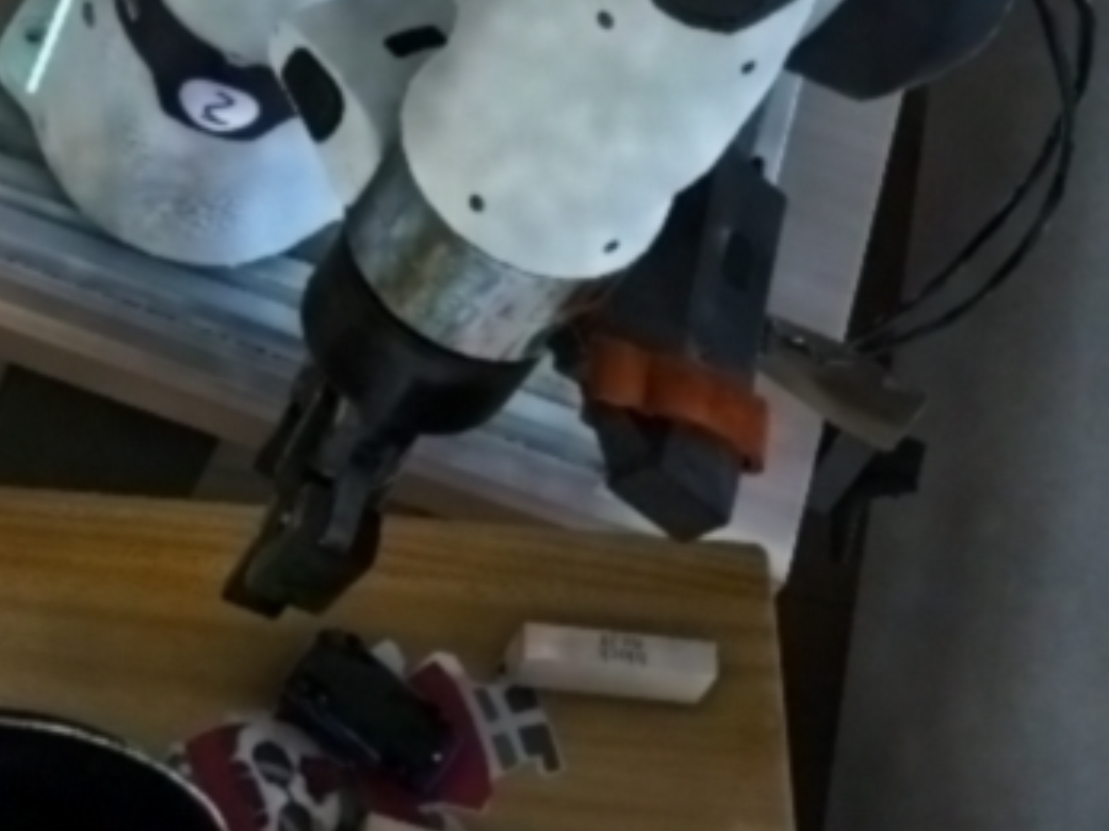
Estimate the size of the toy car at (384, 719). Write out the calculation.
Physical size ≈ 6.8 cm
Opposite edges: (303, 650), (443, 769)
Size in the image = √((443 − 303)² + (769 − 650)²) = 184 px
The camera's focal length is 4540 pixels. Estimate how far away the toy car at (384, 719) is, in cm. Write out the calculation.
Distance from the camera = focal length × physical size / size in the image = 4540 × 6.8 / 184 = 167.8 cm
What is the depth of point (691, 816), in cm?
169.6
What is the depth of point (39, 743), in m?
1.618
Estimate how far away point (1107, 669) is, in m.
2.462
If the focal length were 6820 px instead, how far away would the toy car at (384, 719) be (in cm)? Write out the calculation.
Distance from the camera = focal length × physical size / size in the image = 6820 × 6.8 / 184 = 252.0 cm
